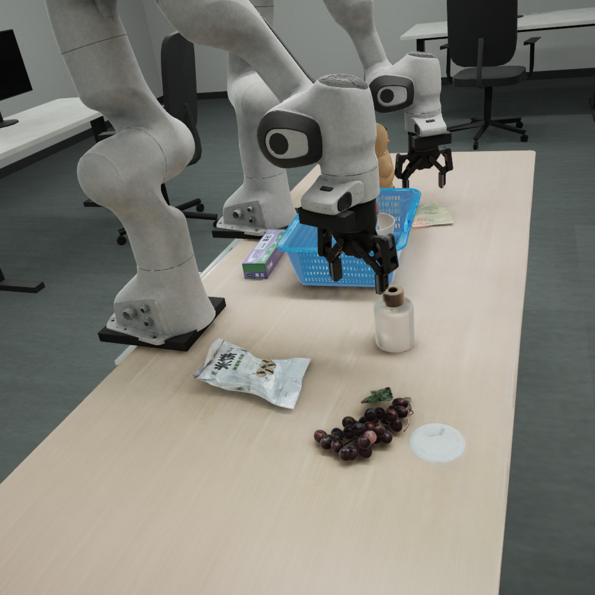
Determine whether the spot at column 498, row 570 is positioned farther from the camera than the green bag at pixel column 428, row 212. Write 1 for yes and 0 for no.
0
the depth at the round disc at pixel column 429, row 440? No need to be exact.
around 85cm
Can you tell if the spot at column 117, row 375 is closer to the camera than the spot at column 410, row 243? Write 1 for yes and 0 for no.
1
